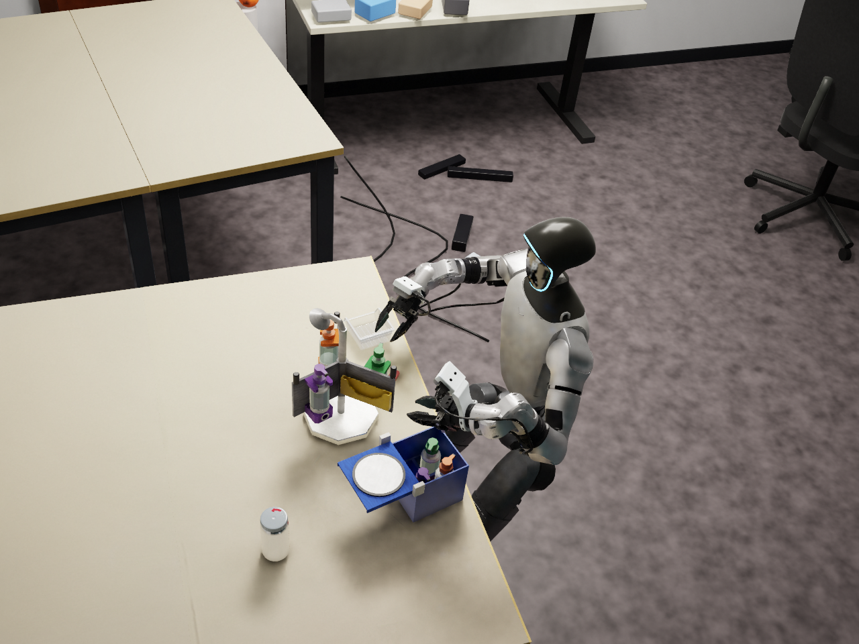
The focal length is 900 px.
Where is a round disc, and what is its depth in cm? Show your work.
Pixel: (385, 467)
Endpoints: (352, 474), (405, 474)
Size in the image = 405 - 352 = 53 px
Physical size ~ 10.3 cm
Distance = focal length * physical size / size in the image = 900 * 10.3 / 53 = 174.9 cm
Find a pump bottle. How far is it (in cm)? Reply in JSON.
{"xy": [323, 394], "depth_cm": 185.9}
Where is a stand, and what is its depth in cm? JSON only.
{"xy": [345, 400], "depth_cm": 204.1}
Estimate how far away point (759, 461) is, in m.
3.061
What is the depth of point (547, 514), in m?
2.832
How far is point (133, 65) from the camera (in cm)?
308.1
